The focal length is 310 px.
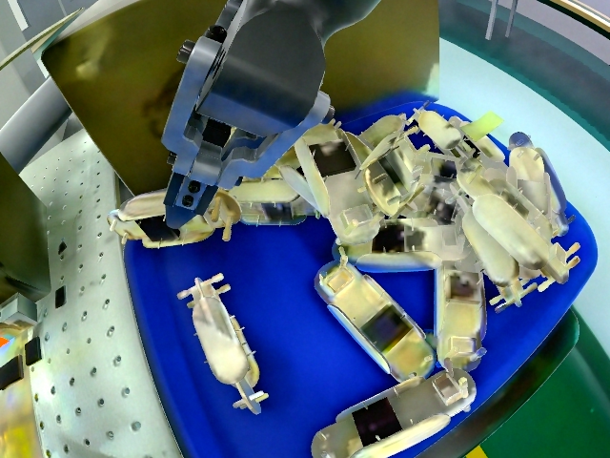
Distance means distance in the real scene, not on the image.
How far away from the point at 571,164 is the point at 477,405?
1.739 m

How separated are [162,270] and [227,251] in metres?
0.055

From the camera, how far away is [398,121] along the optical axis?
24.7 centimetres

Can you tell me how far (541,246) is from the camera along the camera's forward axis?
127 mm

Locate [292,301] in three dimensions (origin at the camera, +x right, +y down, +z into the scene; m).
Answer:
(-0.008, 0.047, 0.198)

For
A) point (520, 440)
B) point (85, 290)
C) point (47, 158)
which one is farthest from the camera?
point (520, 440)

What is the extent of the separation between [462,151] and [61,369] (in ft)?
1.174

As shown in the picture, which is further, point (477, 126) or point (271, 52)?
point (477, 126)

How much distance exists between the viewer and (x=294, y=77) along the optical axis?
66mm

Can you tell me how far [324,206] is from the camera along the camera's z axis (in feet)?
0.553

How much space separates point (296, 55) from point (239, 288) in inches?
6.65

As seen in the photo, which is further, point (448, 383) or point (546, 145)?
point (546, 145)

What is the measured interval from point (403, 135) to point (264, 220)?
121 mm

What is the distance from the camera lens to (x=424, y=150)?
200mm

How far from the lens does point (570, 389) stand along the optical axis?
2.091ft

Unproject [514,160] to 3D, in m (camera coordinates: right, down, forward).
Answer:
(0.146, -0.047, 0.176)

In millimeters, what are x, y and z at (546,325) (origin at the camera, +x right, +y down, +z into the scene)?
(156, 62, 148)

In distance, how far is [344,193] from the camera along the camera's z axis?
17.6 centimetres

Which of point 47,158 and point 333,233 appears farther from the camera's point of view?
point 47,158

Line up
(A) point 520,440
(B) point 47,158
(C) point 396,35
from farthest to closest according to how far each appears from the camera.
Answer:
(A) point 520,440, (B) point 47,158, (C) point 396,35

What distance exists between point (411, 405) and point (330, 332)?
6.8 centimetres

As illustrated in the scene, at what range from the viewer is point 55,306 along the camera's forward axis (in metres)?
0.198

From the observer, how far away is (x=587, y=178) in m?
1.111
